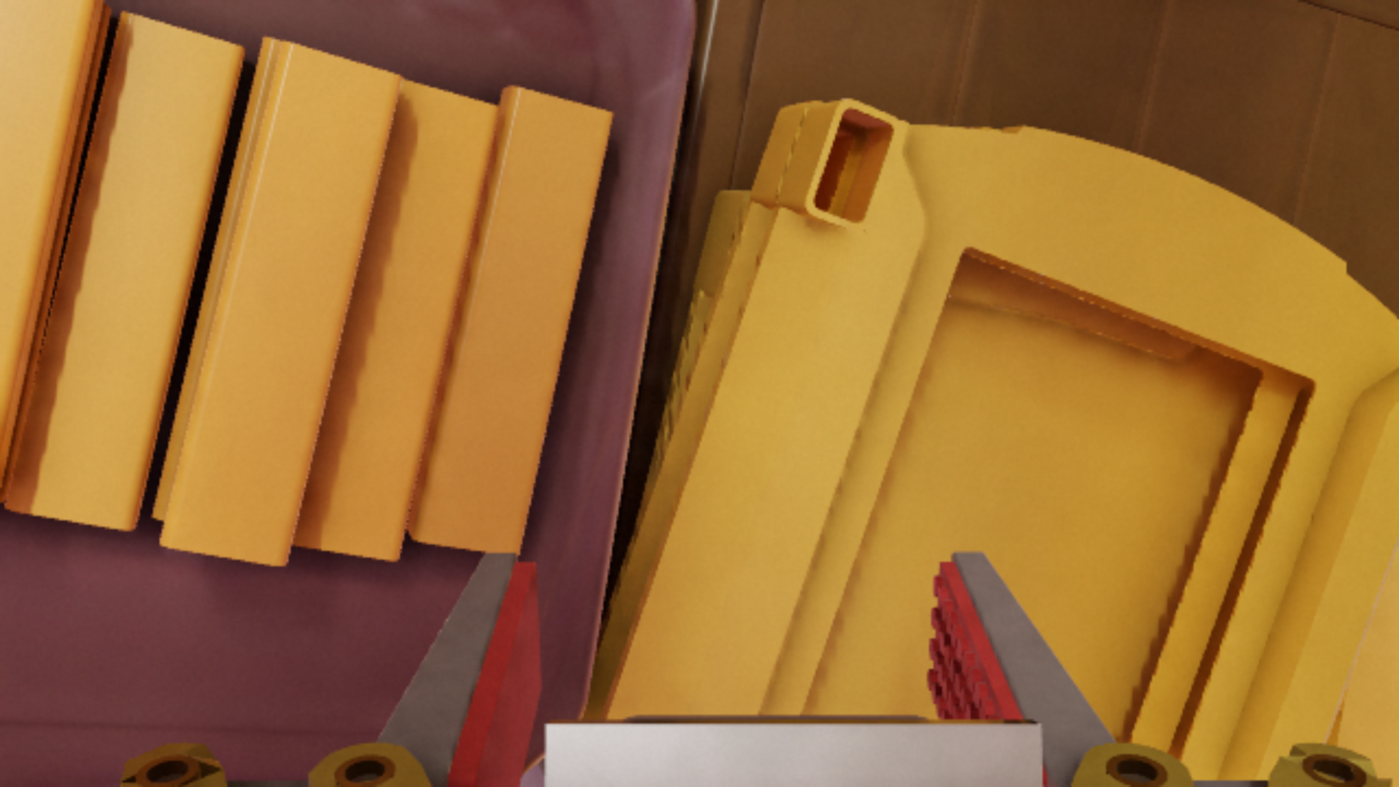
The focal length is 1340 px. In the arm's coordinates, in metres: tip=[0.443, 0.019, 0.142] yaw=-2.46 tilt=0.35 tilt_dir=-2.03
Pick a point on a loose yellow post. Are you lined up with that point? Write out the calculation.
Loose yellow post: pixel (324, 239)
Where the gripper would land: (493, 404)
Gap right in the picture ≈ -0.047 m
Gap up in the picture ≈ 0.050 m
Picture right, in the arm's axes = (cos(yaw), sin(yaw)) = (cos(-2.46), sin(-2.46)) = (-0.777, -0.630)
Picture up, in the arm's axes = (-sin(yaw), cos(yaw)) = (0.630, -0.777)
Move = gap right * picture right + gap up * picture up = -0.047 * (-0.777, -0.630) + 0.050 * (0.630, -0.777) = (0.068, -0.009) m
Target = tip + move = (0.443, 0.019) + (0.068, -0.009) = (0.511, 0.010) m
Distance to move = sqrt(0.068^2 + (-0.009)^2) = 0.069 m
Lined up (within 0.02 m)? 0.069 >= 0.02, so no
